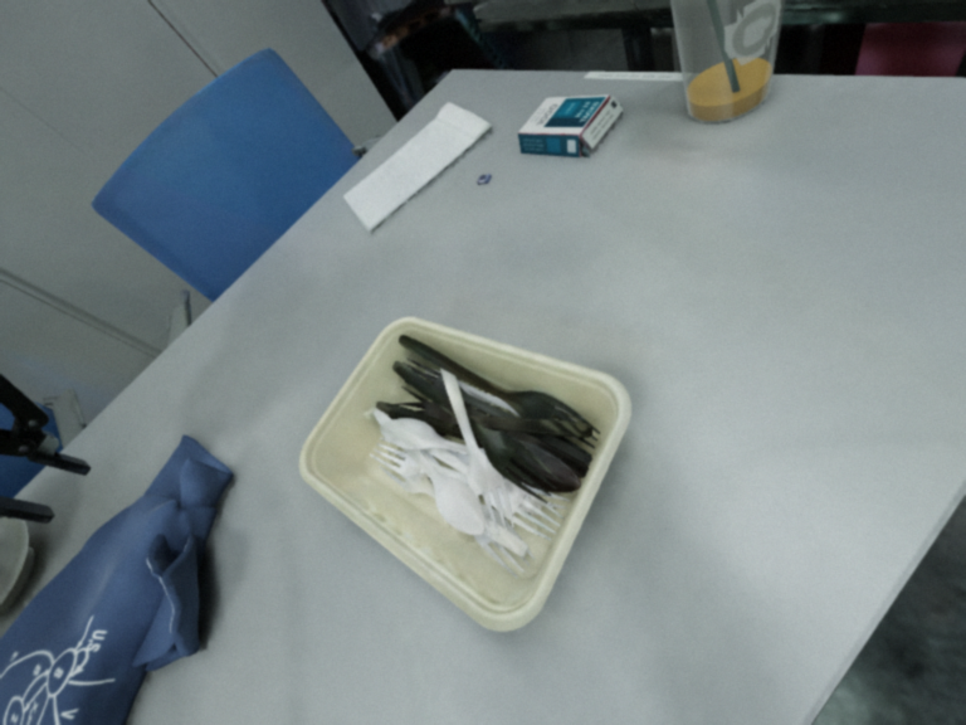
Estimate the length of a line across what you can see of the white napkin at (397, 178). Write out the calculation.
Physical size: about 21.5 cm
Opposite edges: (356, 215), (472, 113)
Size in the image = sqrt((472 - 356)^2 + (215 - 113)^2) = 154 px
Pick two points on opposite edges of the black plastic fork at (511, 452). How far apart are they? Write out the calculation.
Physical size: about 2.5 cm
Opposite edges: (497, 470), (520, 443)
Size in the image = sqrt((520 - 497)^2 + (470 - 443)^2) = 35 px
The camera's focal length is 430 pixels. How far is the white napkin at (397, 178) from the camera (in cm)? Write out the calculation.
Distance = focal length * physical size / size in the image = 430 * 21.5 / 154 = 60.0 cm
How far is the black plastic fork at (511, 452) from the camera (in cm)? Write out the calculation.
Distance = focal length * physical size / size in the image = 430 * 2.5 / 35 = 30.7 cm
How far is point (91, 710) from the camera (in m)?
0.314
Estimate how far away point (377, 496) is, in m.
0.317
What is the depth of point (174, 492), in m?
0.448
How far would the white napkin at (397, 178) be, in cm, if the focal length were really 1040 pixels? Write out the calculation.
Distance = focal length * physical size / size in the image = 1040 * 21.5 / 154 = 145.2 cm
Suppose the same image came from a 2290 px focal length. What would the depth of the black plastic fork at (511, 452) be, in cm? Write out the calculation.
Distance = focal length * physical size / size in the image = 2290 * 2.5 / 35 = 163.6 cm
